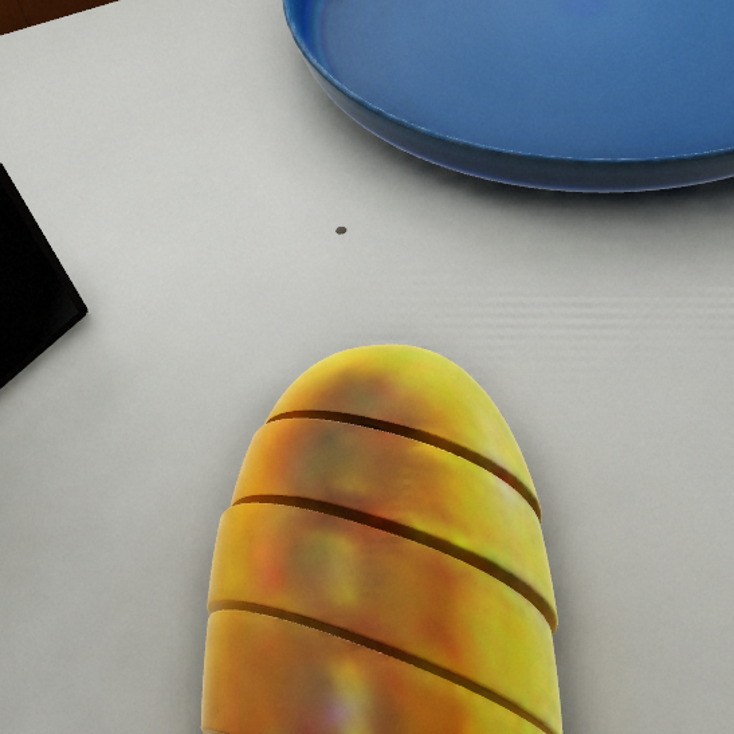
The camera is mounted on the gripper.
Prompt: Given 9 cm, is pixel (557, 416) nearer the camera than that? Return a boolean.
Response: false

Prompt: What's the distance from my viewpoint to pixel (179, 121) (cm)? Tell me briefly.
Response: Roughly 31.0 cm.

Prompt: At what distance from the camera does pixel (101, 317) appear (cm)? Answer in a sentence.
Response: It's 25.0 cm away.

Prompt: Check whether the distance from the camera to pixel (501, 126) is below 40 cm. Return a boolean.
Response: true

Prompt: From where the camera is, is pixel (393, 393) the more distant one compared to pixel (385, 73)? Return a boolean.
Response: false

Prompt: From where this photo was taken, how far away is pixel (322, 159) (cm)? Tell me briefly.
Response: Depth: 28.9 cm.

